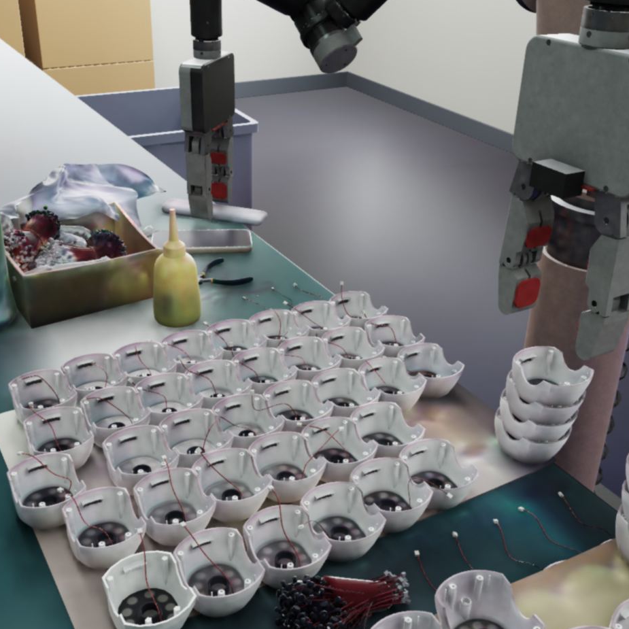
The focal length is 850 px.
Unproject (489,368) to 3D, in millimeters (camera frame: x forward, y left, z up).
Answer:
(2605, -538, -165)

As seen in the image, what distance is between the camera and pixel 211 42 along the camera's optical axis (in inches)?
54.74

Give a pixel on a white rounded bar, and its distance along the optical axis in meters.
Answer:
[250, 214], 1.526 meters

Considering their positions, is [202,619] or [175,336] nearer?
[202,619]

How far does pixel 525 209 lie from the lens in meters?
0.806

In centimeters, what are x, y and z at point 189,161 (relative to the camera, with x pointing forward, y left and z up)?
(144.3, 21.2, 26.0)

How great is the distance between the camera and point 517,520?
0.847m

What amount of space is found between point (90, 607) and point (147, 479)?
0.135 meters

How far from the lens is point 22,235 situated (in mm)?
1219

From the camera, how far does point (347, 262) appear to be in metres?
3.262

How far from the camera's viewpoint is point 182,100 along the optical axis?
1.390 metres

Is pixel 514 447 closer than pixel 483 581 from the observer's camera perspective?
No

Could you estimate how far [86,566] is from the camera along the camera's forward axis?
77.3 centimetres

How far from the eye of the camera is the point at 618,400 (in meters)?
1.490

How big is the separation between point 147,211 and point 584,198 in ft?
2.532

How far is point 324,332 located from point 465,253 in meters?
2.368

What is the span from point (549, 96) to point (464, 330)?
6.882 feet

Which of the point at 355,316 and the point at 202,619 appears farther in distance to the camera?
the point at 355,316
